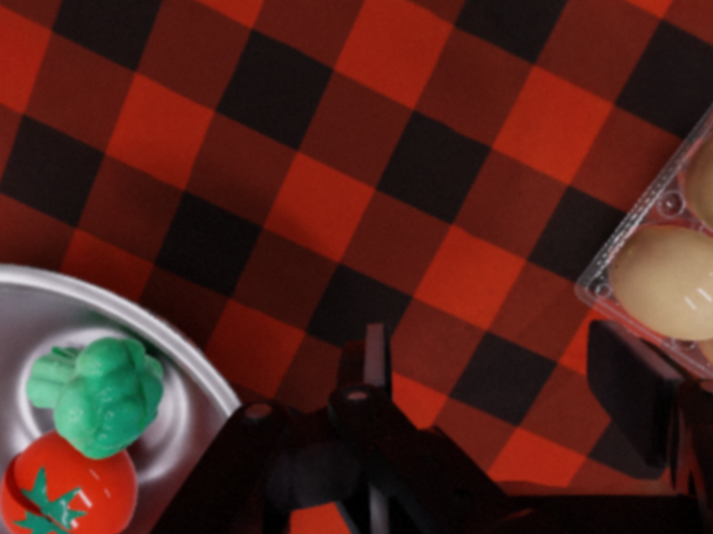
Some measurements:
range to the red tomato toy at pixel (68, 492) (cm) ... 25.8
distance from the spot at (651, 302) to the green broccoli toy at pixel (107, 400) (cm) ... 22.5
the spot at (476, 219) camera depth (cm) ... 26.0
more distant of the spot at (651, 302) / the spot at (396, 449) ... spot at (651, 302)
3D dist the spot at (483, 160) to the red tomato toy at pixel (68, 492) (cm) ... 23.9
measured depth of the green broccoli toy at pixel (107, 400) (cm) ... 24.2
estimated depth of the spot at (630, 352) (cm) ... 13.6
